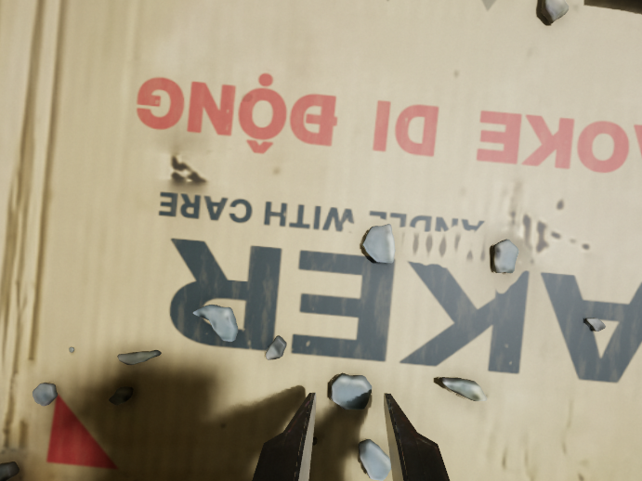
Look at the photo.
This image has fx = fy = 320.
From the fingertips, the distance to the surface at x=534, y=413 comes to nine centimetres.
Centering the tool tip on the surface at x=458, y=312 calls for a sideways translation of five centimetres to the right.
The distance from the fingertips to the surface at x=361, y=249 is six centimetres.
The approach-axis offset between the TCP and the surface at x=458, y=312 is two centimetres.
